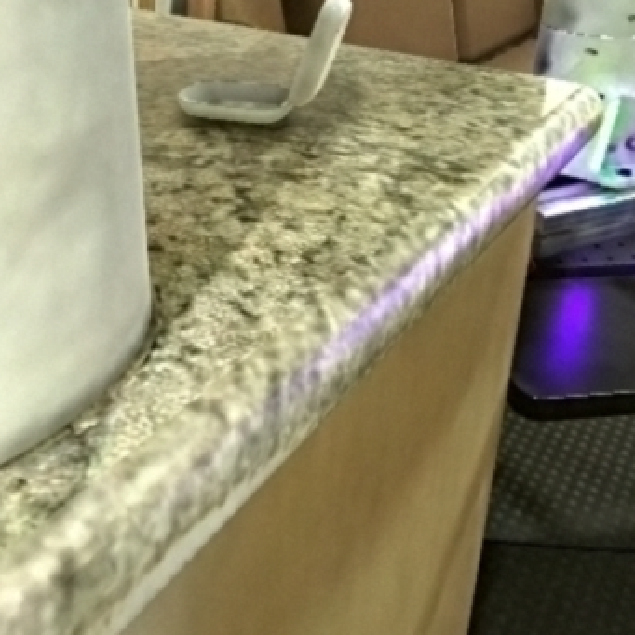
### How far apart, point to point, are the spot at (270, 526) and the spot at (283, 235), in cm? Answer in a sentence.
Going straight from the spot at (270, 526) to the spot at (283, 235) covers 10.7 cm.

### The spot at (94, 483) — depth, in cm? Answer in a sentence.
The spot at (94, 483) lies at roughly 17.7 cm from the camera.

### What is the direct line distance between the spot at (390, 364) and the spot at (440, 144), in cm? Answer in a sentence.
Taking depth into account, the spot at (390, 364) and the spot at (440, 144) are 10.8 cm apart.

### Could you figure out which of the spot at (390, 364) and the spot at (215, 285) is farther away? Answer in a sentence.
Comparing the spot at (215, 285) and the spot at (390, 364), the more distant object is the spot at (390, 364).

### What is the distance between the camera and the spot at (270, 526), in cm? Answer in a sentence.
The spot at (270, 526) is at a depth of 30.0 cm.

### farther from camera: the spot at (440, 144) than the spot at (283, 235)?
yep

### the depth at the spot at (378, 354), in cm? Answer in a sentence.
From the lens, the spot at (378, 354) is about 25.8 cm away.

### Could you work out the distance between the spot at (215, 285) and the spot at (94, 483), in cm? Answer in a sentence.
The 3D distance between the spot at (215, 285) and the spot at (94, 483) comes to 8.6 cm.

